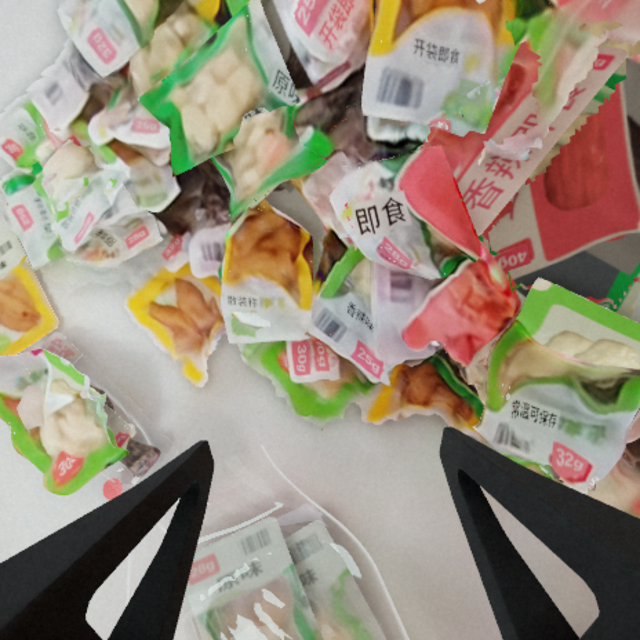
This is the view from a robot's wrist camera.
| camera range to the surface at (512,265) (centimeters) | 18 |
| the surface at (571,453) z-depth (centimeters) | 16 |
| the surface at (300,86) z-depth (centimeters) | 23 |
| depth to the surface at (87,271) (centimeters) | 28 |
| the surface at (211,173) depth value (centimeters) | 26 |
